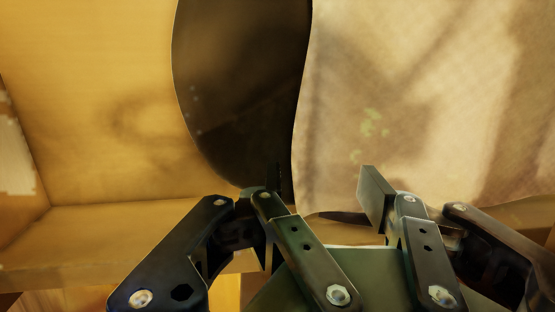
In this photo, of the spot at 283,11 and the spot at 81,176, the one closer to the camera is the spot at 283,11.
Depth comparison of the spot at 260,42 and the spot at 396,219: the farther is the spot at 260,42.
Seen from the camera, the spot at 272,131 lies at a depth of 18.8cm.
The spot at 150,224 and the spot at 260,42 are 14.3cm apart.
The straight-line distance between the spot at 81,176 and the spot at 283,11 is 18.6cm.
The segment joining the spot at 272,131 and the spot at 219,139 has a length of 3.5cm.
